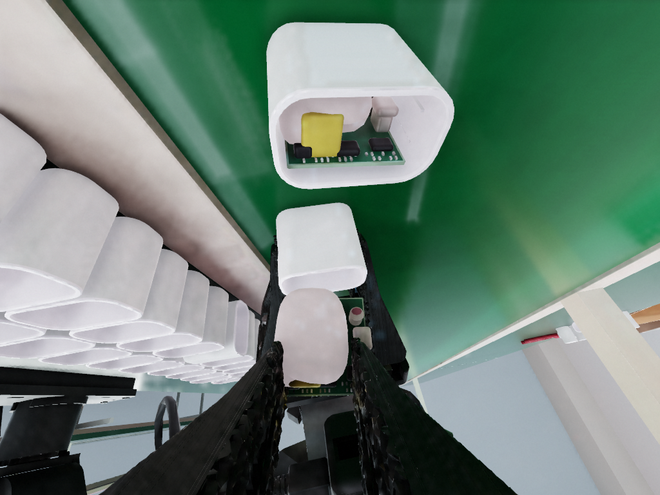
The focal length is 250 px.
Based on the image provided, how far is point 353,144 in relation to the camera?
71 mm

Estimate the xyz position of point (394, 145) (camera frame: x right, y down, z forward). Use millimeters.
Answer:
(20, -32, 77)

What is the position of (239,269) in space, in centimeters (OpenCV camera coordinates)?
(-6.4, 1.6, 17.4)

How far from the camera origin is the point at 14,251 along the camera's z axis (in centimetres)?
7.3

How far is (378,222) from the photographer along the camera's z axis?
16.3cm

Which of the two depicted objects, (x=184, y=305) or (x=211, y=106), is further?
(x=184, y=305)

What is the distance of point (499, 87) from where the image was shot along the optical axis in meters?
0.10

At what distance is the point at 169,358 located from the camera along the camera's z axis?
0.19 metres

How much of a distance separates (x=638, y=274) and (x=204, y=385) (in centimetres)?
85.4

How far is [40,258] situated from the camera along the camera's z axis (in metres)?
0.08

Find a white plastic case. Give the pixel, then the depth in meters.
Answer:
[330, 254], 0.120 meters

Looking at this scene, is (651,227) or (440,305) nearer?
(651,227)

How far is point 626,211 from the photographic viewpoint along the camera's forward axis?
0.667 ft

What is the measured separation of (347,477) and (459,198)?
15.4 cm

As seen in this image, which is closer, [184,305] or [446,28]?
[446,28]

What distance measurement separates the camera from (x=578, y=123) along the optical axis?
120 millimetres

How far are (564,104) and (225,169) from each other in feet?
0.51

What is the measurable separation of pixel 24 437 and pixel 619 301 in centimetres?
100.6
